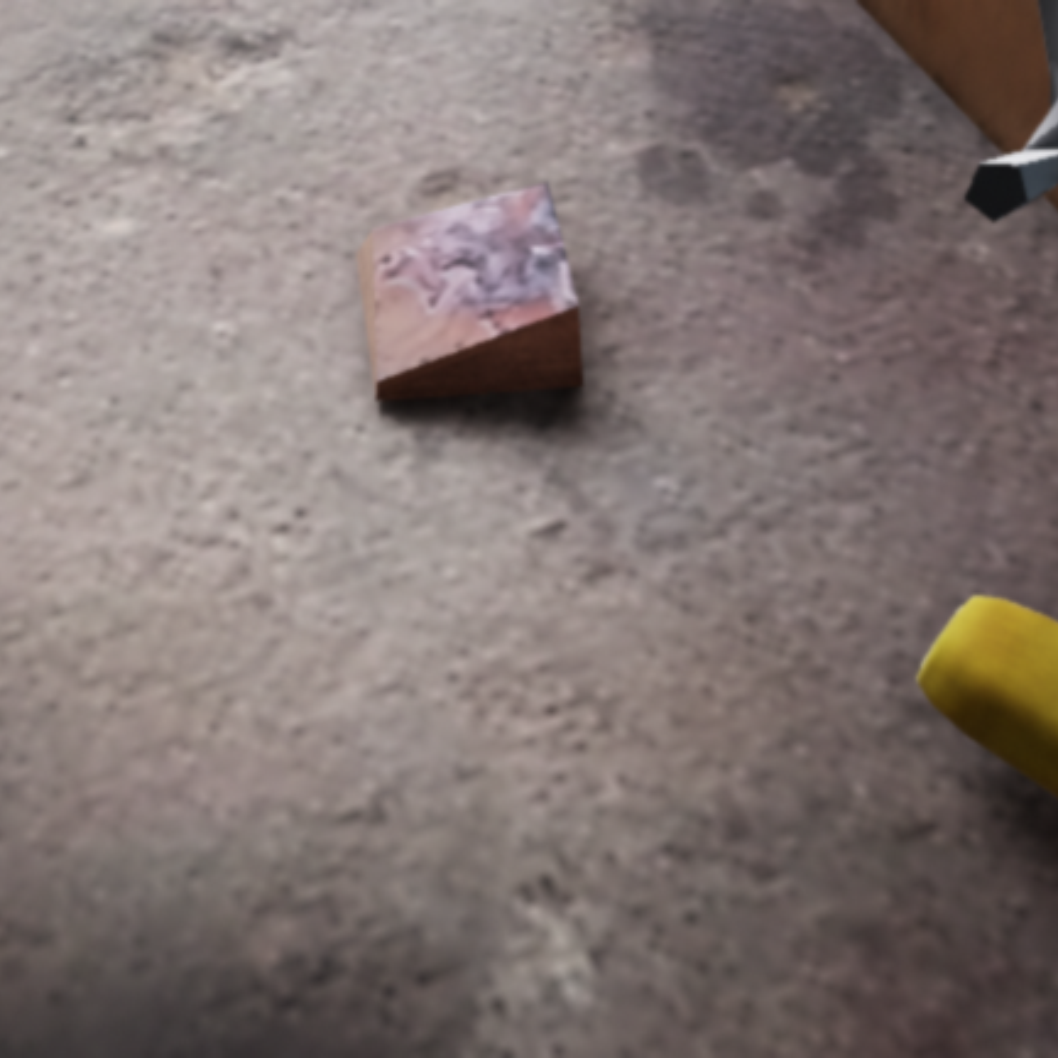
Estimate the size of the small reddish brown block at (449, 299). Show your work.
Actual size: about 6.6 cm
Edges: (362, 311), (572, 283)
Size in pixels = sqrt((572 - 362)^2 + (311 - 283)^2) = 212 px
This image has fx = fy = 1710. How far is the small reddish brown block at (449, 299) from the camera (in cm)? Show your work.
Distance from the camera = focal length * actual size / size in pixels = 1710 * 6.6 / 212 = 53.2 cm
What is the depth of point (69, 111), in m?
0.584
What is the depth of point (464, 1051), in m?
0.411
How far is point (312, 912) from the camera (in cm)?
43.0
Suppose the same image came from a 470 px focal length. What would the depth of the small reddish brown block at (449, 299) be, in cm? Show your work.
Distance from the camera = focal length * actual size / size in pixels = 470 * 6.6 / 212 = 14.6 cm
